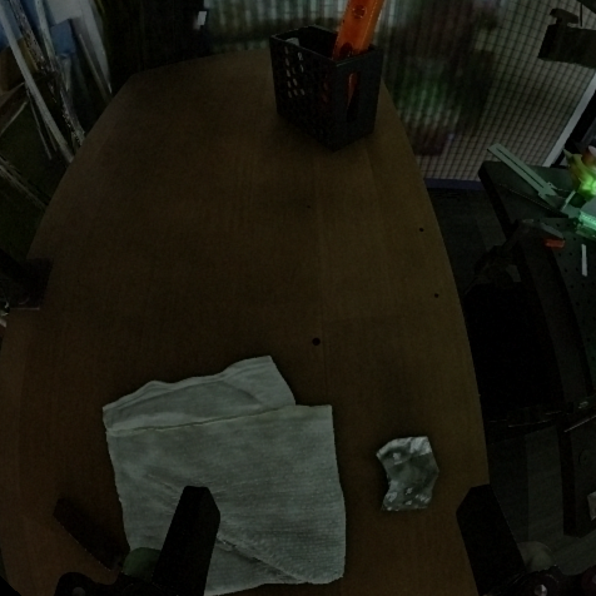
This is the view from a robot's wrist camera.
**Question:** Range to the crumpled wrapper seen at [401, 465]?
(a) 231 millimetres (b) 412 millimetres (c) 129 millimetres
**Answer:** (a) 231 millimetres

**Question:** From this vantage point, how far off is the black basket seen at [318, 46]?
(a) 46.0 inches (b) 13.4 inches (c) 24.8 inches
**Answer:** (b) 13.4 inches

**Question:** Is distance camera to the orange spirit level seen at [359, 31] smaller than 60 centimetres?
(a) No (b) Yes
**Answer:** (b) Yes

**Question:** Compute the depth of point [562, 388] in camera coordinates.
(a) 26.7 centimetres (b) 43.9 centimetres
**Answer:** (a) 26.7 centimetres

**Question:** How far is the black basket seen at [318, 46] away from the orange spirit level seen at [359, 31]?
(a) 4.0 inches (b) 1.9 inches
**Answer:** (a) 4.0 inches

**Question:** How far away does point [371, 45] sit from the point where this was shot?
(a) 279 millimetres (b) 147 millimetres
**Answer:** (a) 279 millimetres

